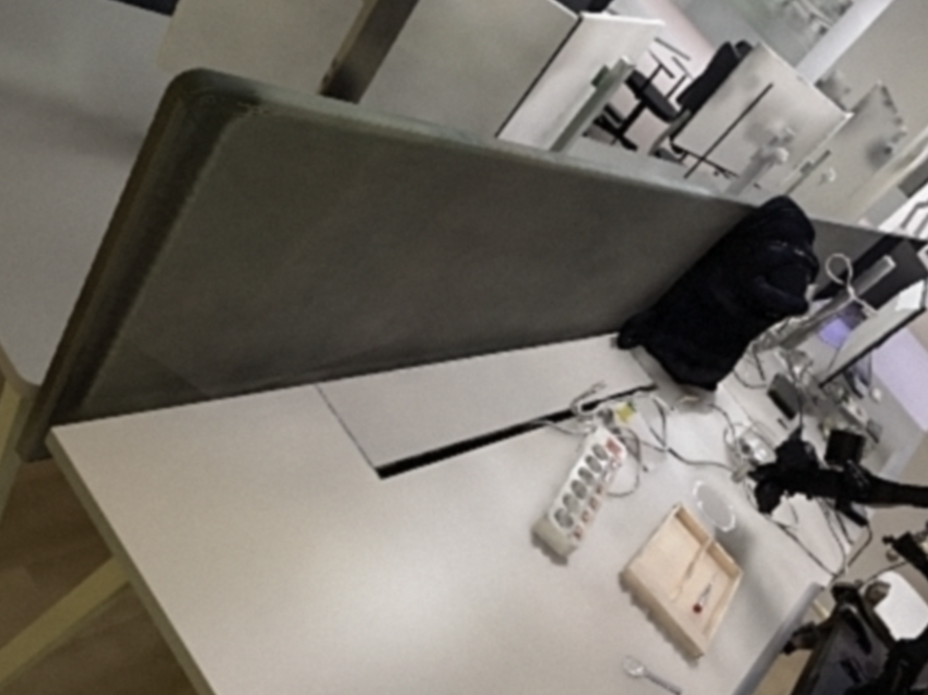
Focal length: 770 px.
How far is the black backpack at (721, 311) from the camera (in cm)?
170.2
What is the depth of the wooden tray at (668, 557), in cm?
129.7
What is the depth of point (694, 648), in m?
1.217
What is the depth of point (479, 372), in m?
1.326
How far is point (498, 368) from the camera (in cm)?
137.5
